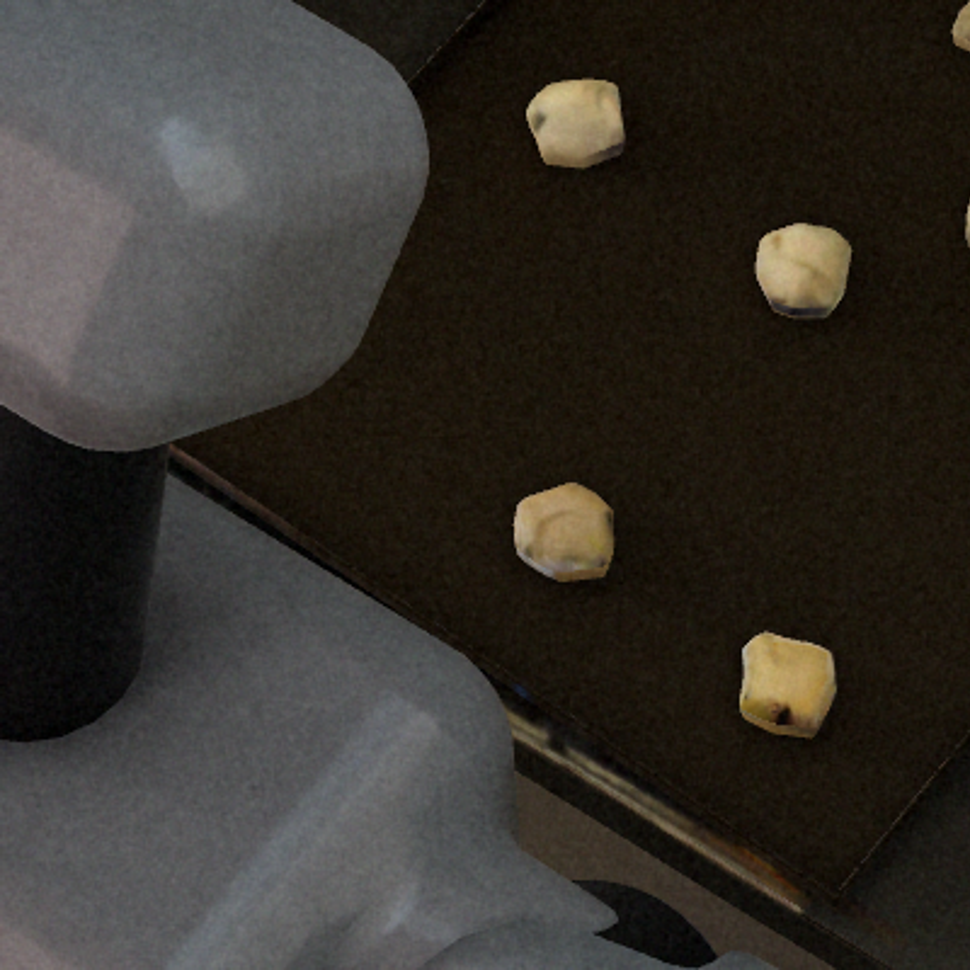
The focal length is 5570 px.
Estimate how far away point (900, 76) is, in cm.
245.5
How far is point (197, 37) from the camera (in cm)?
157.3
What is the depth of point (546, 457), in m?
2.357
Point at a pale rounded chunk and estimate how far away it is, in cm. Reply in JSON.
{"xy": [799, 287], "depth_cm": 237.6}
